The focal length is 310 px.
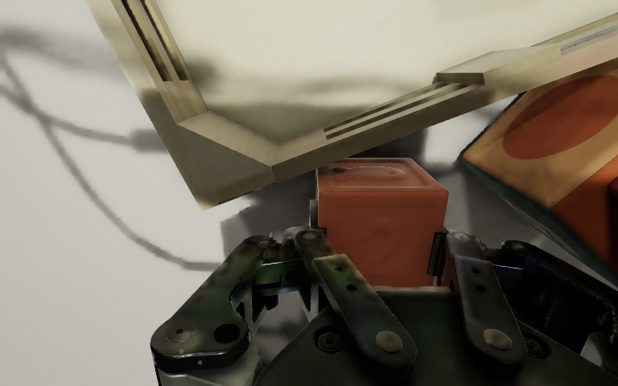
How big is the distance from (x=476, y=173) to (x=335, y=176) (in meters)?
0.089

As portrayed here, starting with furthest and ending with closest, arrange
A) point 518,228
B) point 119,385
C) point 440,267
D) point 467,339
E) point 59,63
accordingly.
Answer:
point 119,385 > point 518,228 > point 59,63 > point 440,267 > point 467,339

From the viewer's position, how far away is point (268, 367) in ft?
0.232

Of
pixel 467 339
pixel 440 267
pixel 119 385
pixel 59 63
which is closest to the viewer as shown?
pixel 467 339

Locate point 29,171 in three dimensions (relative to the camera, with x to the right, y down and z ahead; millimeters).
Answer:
(-172, -13, 192)

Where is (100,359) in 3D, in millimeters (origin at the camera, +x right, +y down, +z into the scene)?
(-165, 133, 248)

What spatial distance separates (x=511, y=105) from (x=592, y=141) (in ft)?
0.233

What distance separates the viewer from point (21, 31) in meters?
0.165

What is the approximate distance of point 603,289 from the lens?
0.094m

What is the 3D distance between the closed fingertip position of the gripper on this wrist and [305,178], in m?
0.047

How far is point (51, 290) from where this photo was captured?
0.735 feet

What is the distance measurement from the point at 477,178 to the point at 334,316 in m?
0.155

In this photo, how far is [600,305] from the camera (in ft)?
0.297

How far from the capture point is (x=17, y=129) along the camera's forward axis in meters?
0.183

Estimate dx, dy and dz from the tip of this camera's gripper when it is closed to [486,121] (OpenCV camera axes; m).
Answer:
(0.074, -0.055, 0.013)

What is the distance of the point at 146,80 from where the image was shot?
12.4 cm

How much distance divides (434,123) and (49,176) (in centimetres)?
22.3

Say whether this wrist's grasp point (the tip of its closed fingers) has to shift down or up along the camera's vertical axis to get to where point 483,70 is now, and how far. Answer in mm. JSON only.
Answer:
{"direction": "up", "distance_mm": 63}

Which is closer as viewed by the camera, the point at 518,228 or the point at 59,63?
the point at 59,63

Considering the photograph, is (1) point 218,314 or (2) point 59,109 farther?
(2) point 59,109

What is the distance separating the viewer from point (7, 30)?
0.540ft

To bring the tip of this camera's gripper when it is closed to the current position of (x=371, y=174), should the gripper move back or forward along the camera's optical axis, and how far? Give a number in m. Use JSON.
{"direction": "back", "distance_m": 0.024}

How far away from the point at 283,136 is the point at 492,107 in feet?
0.402

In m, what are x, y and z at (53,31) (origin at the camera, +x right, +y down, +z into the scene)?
(-0.135, -0.085, 0.165)

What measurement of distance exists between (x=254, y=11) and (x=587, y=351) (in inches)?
7.29

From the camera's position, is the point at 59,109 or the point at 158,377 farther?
the point at 59,109

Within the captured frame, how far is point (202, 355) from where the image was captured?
0.072 m
